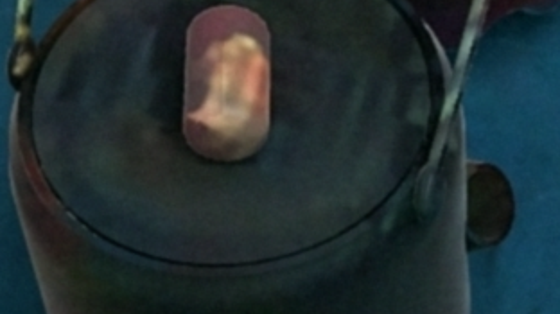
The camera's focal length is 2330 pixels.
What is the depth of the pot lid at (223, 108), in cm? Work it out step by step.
Actual size ≈ 6.6 cm
Edge pixels: (32, 108), (428, 108)
Apparent size = 428 - 32 = 396 px
Depth = focal length * actual size / apparent size = 2330 * 6.6 / 396 = 38.8 cm
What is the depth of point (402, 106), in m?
0.38
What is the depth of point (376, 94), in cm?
37.9
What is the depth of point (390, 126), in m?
0.38
